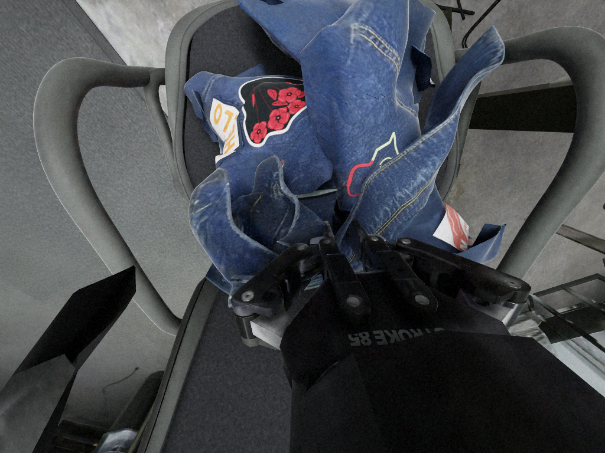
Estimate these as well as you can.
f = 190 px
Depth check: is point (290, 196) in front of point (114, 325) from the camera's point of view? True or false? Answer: True
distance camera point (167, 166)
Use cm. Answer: Looks like 81.9 cm.
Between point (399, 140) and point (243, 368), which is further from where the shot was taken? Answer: Point (243, 368), by depth.
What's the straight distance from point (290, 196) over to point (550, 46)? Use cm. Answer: It's about 33.0 cm.
